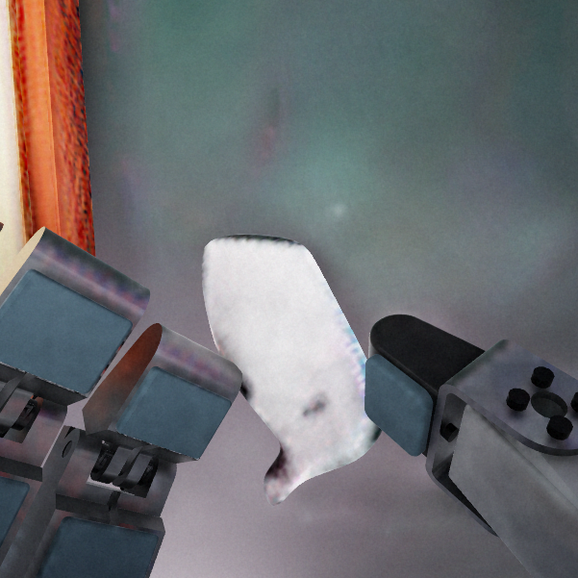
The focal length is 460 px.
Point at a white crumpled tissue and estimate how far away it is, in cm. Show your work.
Pixel: (270, 315)
Edge pixels: (251, 233), (330, 471)
Size in the image = sqrt((330 - 251)**2 + (471 - 233)**2) = 251 px
Actual size ~ 6.7 cm
Depth = focal length * actual size / size in the image = 460 * 6.7 / 251 = 12.3 cm
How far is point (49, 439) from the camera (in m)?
0.101
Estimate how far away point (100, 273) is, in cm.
9.7
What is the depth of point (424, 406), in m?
0.095
